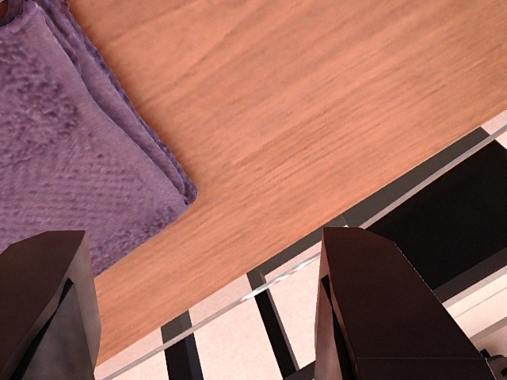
Q: Looking at this frame, how far are the fingertips from the point at (506, 329), in metres?
A: About 0.313 m.
Q: Tell me which way, left or right, the TCP should go for the point at (107, 73).
A: Left.
Q: Determine the left-right offset of the point at (110, 167) from the fingertips. Report lengths in metres.
A: 0.042 m to the left.
Q: How far in front of the tool tip does the point at (110, 167) sit along the gripper's pointing direction, ignoring sideways offset, in metres?
A: About 0.100 m.
